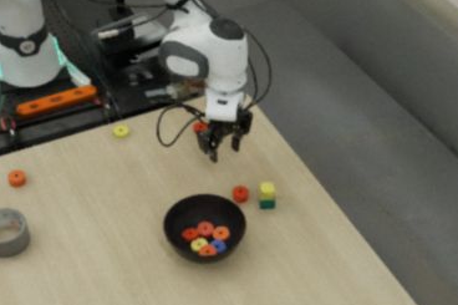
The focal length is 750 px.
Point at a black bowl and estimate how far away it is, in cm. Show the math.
Location: (235, 223)
Endpoints: (163, 229), (244, 229)
Size in the image = 244 - 163 = 81 px
Real size ≈ 17.0 cm
Distance from the camera = focal length × real size / size in the image = 750 × 17.0 / 81 = 157.4 cm
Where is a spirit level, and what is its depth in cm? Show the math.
Location: (42, 103)
Endpoints: (17, 113), (95, 90)
Size in the image = √((95 - 17)² + (113 - 90)²) = 81 px
Real size ≈ 19.3 cm
Distance from the camera = focal length × real size / size in the image = 750 × 19.3 / 81 = 178.7 cm
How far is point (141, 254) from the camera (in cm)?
158.5
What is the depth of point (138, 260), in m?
1.573
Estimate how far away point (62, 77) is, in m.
1.895
